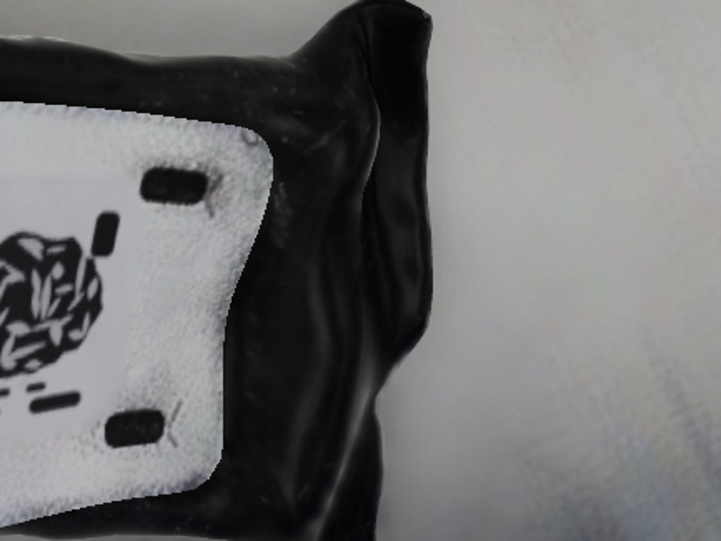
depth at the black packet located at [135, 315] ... 187 mm
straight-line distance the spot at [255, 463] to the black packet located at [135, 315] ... 28 mm
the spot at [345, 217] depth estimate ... 188 mm
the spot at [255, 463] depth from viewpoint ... 197 mm
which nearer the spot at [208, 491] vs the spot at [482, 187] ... the spot at [208, 491]
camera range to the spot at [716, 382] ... 259 mm
